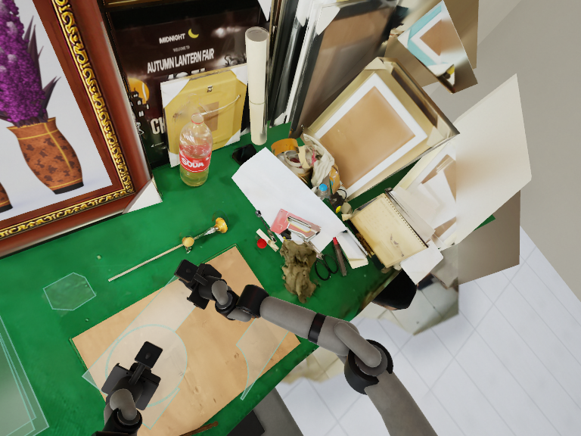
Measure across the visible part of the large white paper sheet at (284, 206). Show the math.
Physical size ≈ 17.5 cm
Edges: (267, 224), (305, 185)
Size in the image = sqrt((305 - 267)^2 + (224 - 185)^2) = 54 px
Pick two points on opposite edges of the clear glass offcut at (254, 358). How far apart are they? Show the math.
Physical size ≈ 9.4 cm
Edges: (236, 346), (265, 365)
Size in the image = sqrt((265 - 236)^2 + (365 - 346)^2) = 35 px
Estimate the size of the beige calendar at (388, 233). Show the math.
Physical size ≈ 21.4 cm
Edges: (366, 202), (407, 258)
Size in the image = sqrt((407 - 366)^2 + (258 - 202)^2) = 69 px
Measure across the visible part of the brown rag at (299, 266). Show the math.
Physical size ≈ 9.3 cm
Edges: (282, 266), (311, 266)
Size in the image = 311 - 282 = 29 px
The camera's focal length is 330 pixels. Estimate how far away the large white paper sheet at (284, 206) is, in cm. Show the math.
Distance from the camera = focal length * physical size / size in the image = 330 * 17.5 / 54 = 106.9 cm
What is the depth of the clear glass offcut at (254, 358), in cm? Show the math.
Distance from the camera = focal length * physical size / size in the image = 330 * 9.4 / 35 = 88.6 cm
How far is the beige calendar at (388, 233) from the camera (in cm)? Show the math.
Distance from the camera = focal length * physical size / size in the image = 330 * 21.4 / 69 = 102.3 cm
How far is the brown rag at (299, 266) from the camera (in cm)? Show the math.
Distance from the camera = focal length * physical size / size in the image = 330 * 9.3 / 29 = 105.8 cm
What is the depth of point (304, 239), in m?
1.05
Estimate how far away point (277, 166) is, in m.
1.01
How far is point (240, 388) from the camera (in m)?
0.85
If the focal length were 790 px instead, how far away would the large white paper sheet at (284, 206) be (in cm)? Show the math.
Distance from the camera = focal length * physical size / size in the image = 790 * 17.5 / 54 = 256.0 cm
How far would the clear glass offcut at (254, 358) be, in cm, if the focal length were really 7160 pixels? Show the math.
Distance from the camera = focal length * physical size / size in the image = 7160 * 9.4 / 35 = 1923.0 cm
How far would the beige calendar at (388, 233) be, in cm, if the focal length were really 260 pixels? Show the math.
Distance from the camera = focal length * physical size / size in the image = 260 * 21.4 / 69 = 80.6 cm
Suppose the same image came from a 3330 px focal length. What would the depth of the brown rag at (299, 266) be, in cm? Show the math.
Distance from the camera = focal length * physical size / size in the image = 3330 * 9.3 / 29 = 1067.9 cm
